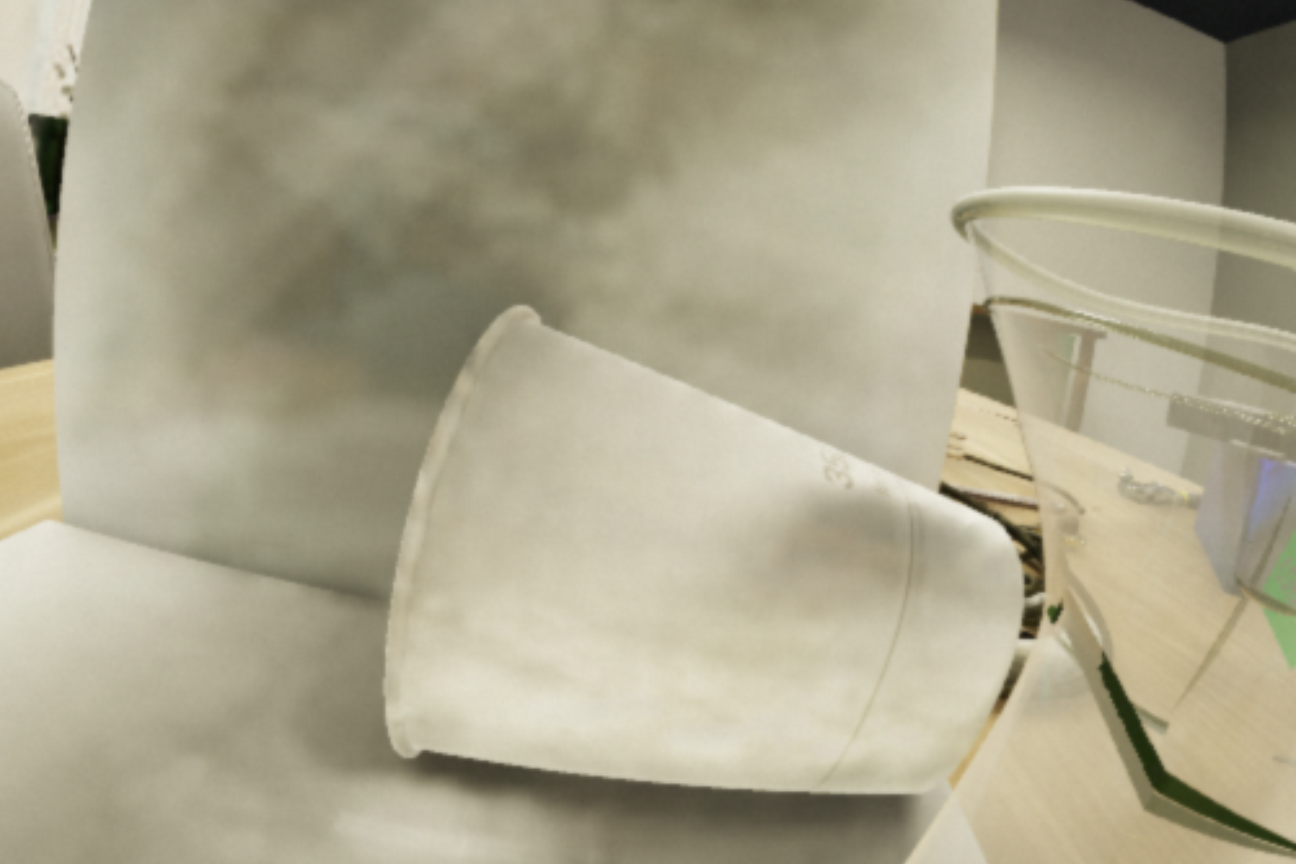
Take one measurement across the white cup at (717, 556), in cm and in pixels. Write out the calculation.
Real size ≈ 7.2 cm
Endpoints: (617, 778), (778, 424)
Apparent size = sqrt((778 - 617)^2 + (778 - 424)^2) = 389 px
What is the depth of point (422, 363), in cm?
19.2
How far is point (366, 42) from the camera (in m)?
0.175
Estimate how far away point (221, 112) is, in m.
0.181
